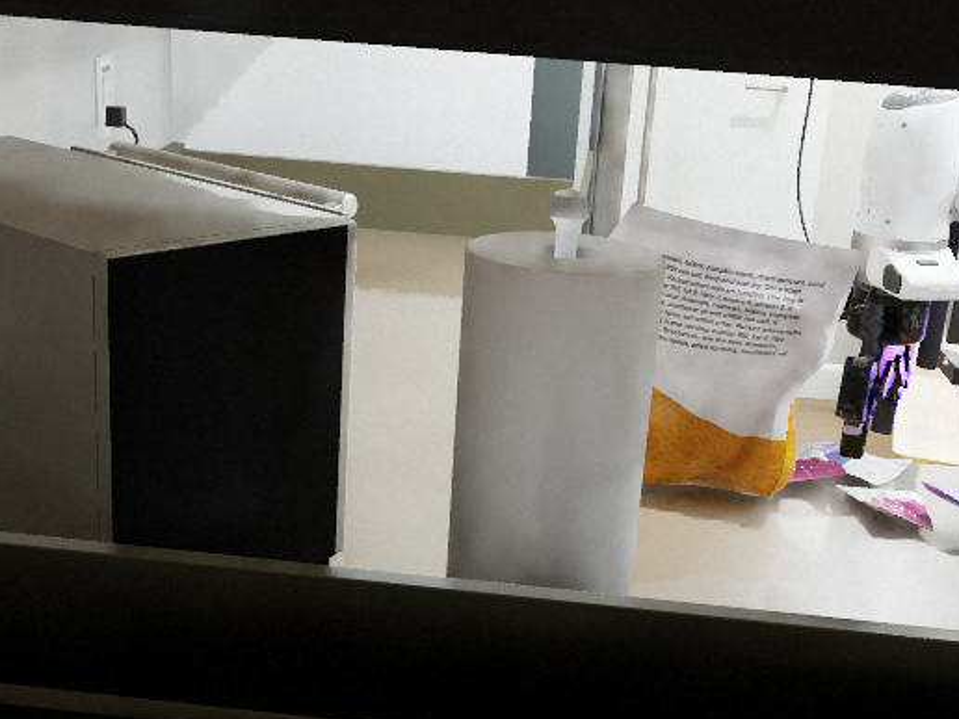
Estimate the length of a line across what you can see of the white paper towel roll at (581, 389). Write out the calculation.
Actual size ≈ 12.8 cm
Opposite edges: (457, 377), (650, 397)
Size in pixels = √((650 - 457)² + (397 - 377)²) = 194 px
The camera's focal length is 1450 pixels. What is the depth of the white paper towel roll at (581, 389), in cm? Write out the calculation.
Distance = focal length × actual size / size in pixels = 1450 × 12.8 / 194 = 95.7 cm
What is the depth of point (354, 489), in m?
1.34
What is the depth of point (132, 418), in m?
0.97
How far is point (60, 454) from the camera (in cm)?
101.2
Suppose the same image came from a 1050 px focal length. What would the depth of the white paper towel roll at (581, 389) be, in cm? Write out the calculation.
Distance = focal length × actual size / size in pixels = 1050 × 12.8 / 194 = 69.3 cm
